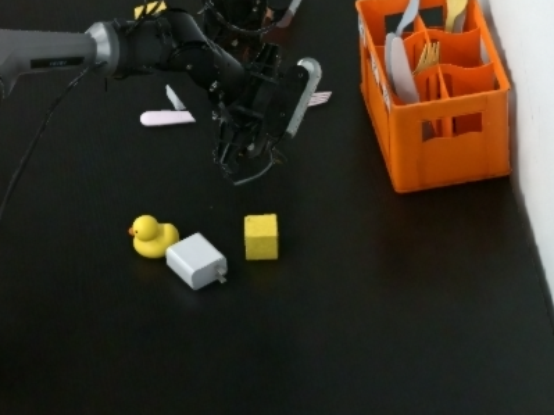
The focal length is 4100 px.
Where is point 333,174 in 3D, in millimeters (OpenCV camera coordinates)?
(63, -37, 4572)

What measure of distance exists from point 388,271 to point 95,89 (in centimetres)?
46.3

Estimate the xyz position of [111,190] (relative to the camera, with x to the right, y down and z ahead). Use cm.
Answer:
(-18.4, -1.9, 457.1)

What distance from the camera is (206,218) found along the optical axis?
4.528 m

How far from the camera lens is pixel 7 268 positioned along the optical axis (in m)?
4.485

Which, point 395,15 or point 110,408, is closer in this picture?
point 110,408

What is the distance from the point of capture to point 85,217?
14.896ft

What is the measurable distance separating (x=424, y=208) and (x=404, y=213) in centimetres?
2.2

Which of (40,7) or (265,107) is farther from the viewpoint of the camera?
(40,7)

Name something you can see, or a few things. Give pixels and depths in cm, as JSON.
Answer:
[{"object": "yellow spoon", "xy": [456, 0], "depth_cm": 460.2}, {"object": "yellow rubber duck", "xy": [157, 244], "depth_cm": 447.5}, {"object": "white charger plug", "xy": [211, 267], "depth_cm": 443.6}, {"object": "yellow cube", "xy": [267, 240], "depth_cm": 445.4}, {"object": "pale pinkish-grey knife", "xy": [404, 95], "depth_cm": 451.0}]

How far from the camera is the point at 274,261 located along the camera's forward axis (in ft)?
14.666

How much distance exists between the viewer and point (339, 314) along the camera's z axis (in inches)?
173.34

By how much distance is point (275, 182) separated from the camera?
456.7 cm

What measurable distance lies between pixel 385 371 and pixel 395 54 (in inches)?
14.84

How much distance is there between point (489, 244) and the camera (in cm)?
447.2

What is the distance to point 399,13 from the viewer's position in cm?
477.6

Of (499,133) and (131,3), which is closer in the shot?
(499,133)

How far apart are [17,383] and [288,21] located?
52.8 centimetres
